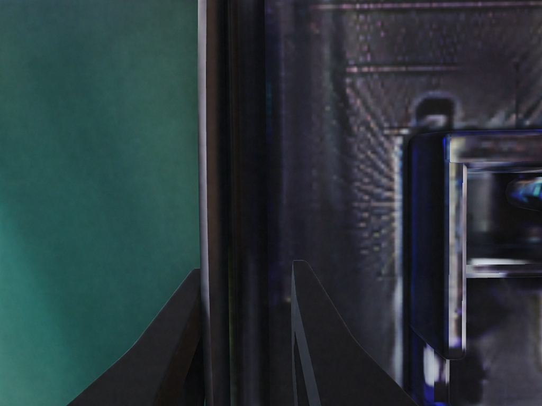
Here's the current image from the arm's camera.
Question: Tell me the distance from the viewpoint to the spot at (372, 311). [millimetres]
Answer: 157

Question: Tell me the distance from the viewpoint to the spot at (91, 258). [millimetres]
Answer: 161

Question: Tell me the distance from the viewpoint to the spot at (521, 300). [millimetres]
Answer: 151

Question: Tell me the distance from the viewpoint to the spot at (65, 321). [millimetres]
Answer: 162

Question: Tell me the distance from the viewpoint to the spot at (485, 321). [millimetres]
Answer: 152

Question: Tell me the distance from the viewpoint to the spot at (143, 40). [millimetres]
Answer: 158

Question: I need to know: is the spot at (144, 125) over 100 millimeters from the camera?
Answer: yes

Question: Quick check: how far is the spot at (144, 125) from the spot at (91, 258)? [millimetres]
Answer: 44

